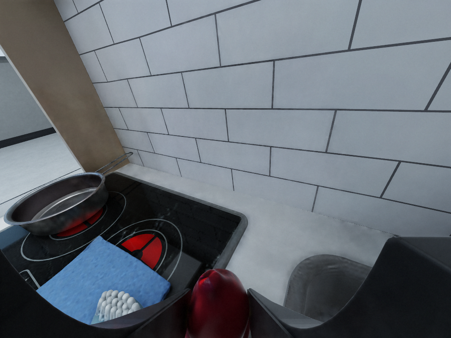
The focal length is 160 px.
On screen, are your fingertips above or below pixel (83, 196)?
Below
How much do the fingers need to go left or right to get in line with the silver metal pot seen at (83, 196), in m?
Left 0.209 metres
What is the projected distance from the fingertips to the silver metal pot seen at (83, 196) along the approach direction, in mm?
About 148 millimetres
